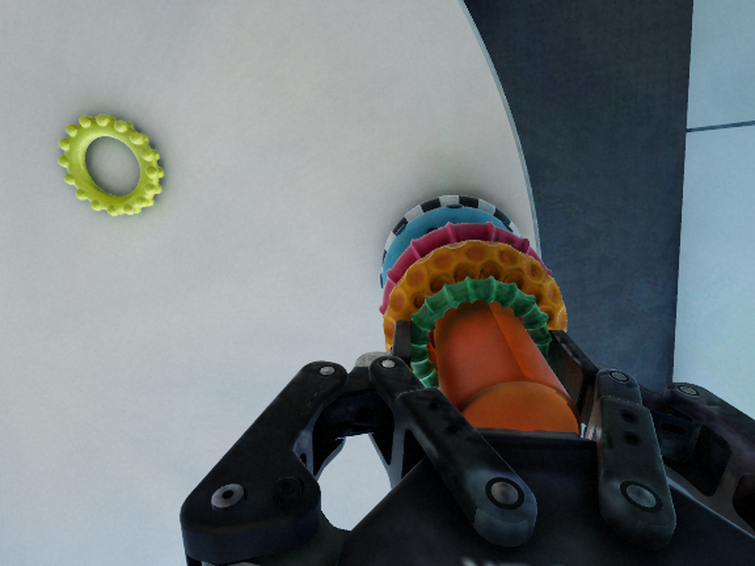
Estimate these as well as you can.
* **TCP aim correction toward the yellow-green ring at (79,135) (centimeters):** left by 25.4, up by 9.5
* **forward gap from the fingertips along the tool axis to the yellow-green ring at (79,135) (centimeters):** 11.7
